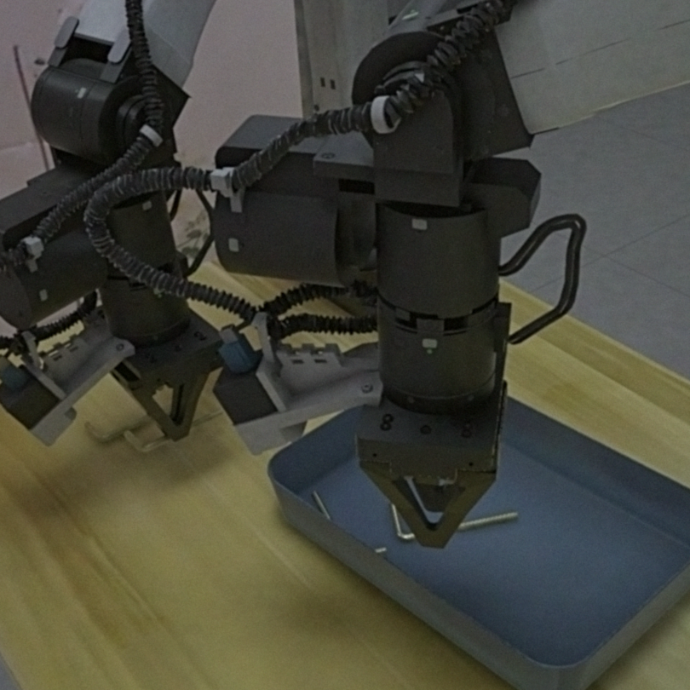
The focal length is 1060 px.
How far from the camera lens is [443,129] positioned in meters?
0.401

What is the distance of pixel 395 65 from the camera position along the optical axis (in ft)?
1.337

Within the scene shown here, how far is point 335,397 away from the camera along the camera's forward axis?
20.40 inches

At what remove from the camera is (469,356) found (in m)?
0.487

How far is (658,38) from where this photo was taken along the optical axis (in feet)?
1.257

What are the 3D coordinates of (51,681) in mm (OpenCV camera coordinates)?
(-178, 204, 631)

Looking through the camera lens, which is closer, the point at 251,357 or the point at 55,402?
the point at 251,357

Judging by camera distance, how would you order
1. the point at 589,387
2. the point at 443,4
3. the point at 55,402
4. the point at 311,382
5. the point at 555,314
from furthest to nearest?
the point at 589,387 → the point at 55,402 → the point at 311,382 → the point at 555,314 → the point at 443,4

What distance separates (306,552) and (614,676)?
0.709ft

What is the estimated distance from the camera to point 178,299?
2.350 ft

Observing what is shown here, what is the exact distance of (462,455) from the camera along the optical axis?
0.483 m

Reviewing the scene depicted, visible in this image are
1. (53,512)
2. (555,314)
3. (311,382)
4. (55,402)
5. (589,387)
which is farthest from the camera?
(589,387)

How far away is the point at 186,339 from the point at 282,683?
24.0 cm

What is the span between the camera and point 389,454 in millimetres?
491

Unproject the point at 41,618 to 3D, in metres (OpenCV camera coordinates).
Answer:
(-0.196, 0.177, 0.674)

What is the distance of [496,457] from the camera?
1.650ft

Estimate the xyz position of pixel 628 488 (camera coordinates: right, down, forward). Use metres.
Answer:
(0.191, 0.097, 0.707)

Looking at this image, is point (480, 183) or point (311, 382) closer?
point (480, 183)

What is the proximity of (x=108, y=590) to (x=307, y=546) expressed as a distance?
0.443 feet

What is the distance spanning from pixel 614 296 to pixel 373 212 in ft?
6.319

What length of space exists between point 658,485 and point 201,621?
309 mm

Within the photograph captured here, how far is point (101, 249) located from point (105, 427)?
34.6cm

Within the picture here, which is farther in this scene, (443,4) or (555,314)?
(555,314)
